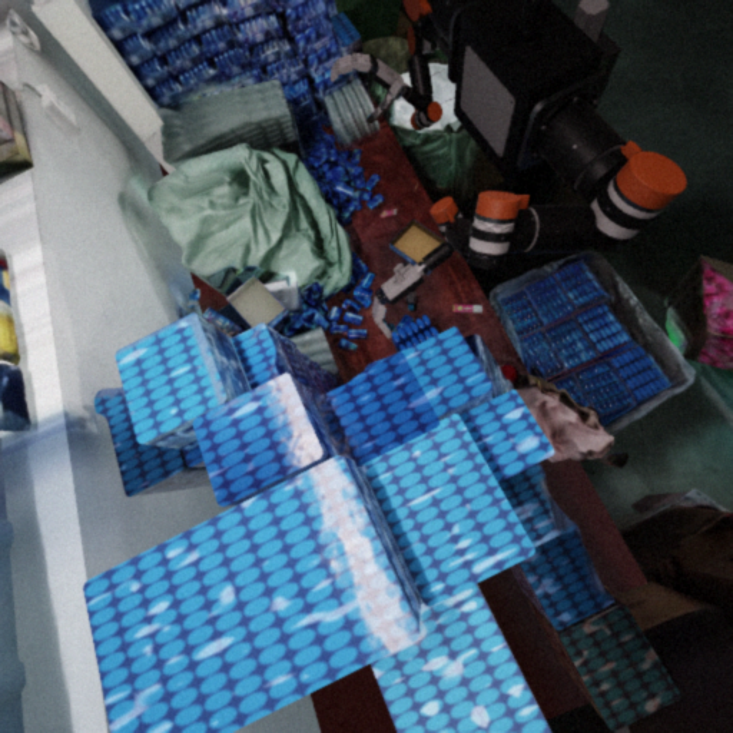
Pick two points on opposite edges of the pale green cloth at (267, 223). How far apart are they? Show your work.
Actual size ≈ 48.8 cm
Edge pixels: (186, 267), (323, 194)
Size in pixels = √((323 − 186)² + (267 − 194)²) = 155 px
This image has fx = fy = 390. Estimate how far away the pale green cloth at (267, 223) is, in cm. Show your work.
Depth = focal length × actual size / size in pixels = 390 × 48.8 / 155 = 122.8 cm
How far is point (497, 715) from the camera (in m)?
0.553
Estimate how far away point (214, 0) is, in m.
1.210
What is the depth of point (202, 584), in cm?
50.8
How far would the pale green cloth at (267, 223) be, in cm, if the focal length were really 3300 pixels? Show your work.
Depth = focal length × actual size / size in pixels = 3300 × 48.8 / 155 = 1039.0 cm
